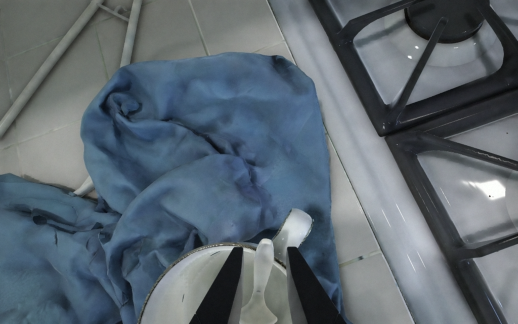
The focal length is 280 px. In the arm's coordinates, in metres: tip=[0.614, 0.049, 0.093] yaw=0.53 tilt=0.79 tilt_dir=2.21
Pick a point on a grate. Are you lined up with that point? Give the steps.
Grate: pixel (344, 42)
Going straight down, the gripper lands at: (266, 252)
Offset right in the image ≈ 0.071 m
Offset up in the image ≈ 0.197 m
Image right, in the arm's axes = (cos(yaw), sin(yaw)) = (cos(0.53), sin(0.53)) = (0.863, 0.506)
Image up, in the arm's axes = (-sin(yaw), cos(yaw)) = (-0.506, 0.863)
Move = offset right × image right + offset up × image up = 0.071 × (0.863, 0.506) + 0.197 × (-0.506, 0.863) = (-0.038, 0.206) m
New position = tip + move = (0.614, 0.049) + (-0.038, 0.206) = (0.576, 0.255) m
Length of the move = √((-0.038)² + 0.206²) = 0.209 m
Lined up (within 0.02 m)? 0.209 ≥ 0.02, so no
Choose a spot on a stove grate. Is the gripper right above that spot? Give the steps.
Stove grate: pixel (482, 300)
Going straight down, the gripper lands at: (266, 252)
Offset right in the image ≈ 0.159 m
Offset up in the image ≈ -0.043 m
Image right, in the arm's axes = (cos(yaw), sin(yaw)) = (cos(0.53), sin(0.53)) = (0.863, 0.506)
Image up, in the arm's axes = (-sin(yaw), cos(yaw)) = (-0.506, 0.863)
Move = offset right × image right + offset up × image up = 0.159 × (0.863, 0.506) + (-0.043) × (-0.506, 0.863) = (0.159, 0.043) m
New position = tip + move = (0.614, 0.049) + (0.159, 0.043) = (0.773, 0.092) m
Length of the move = √(0.159² + 0.043²) = 0.165 m
Lined up (within 0.02 m)? 0.165 ≥ 0.02, so no
